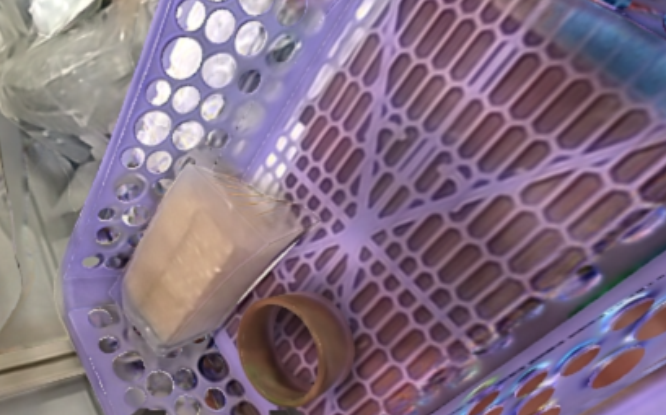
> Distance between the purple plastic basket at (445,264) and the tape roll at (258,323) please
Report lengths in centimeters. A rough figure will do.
about 16 cm
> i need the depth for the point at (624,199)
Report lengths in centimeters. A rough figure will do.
about 27 cm
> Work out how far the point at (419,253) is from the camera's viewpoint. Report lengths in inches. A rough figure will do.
about 13 in
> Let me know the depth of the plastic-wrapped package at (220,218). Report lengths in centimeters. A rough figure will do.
about 32 cm
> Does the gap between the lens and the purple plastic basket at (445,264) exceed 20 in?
no
